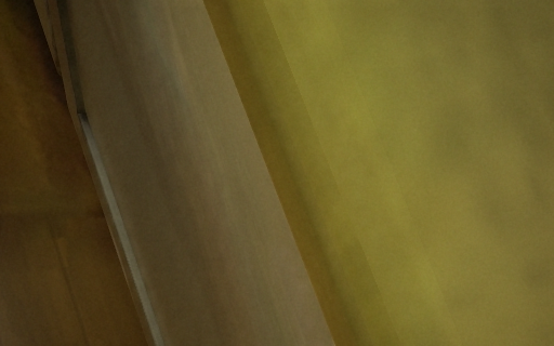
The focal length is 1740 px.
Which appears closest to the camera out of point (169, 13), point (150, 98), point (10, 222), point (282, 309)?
point (282, 309)

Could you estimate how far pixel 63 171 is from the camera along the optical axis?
124.4 cm

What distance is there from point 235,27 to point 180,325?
2.150ft

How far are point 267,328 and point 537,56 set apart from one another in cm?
32.9

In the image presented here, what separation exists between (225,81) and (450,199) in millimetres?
263

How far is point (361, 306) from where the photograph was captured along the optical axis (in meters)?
0.231

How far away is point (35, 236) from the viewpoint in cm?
122.2

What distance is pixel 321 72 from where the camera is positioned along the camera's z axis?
0.242 meters

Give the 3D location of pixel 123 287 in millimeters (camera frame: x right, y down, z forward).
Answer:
(-106, 79, 1207)

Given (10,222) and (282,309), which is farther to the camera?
(10,222)

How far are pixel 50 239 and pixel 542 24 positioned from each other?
99.7cm

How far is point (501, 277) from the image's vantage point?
22.9cm

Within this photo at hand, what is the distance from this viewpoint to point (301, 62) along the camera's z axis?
24.4 centimetres

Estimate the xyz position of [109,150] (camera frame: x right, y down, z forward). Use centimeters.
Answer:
(-9.8, -1.3, 101.4)

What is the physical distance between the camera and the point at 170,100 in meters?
0.638

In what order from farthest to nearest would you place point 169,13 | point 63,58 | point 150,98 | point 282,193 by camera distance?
point 63,58 → point 150,98 → point 169,13 → point 282,193

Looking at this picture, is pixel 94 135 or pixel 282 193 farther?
pixel 94 135

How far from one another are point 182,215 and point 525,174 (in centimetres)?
49.1

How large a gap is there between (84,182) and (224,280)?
610 mm

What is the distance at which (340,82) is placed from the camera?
0.793 feet

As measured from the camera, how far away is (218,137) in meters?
0.543

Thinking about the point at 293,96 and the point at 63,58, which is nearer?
the point at 293,96

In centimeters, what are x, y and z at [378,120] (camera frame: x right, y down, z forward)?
(1.4, -0.7, 23.9)
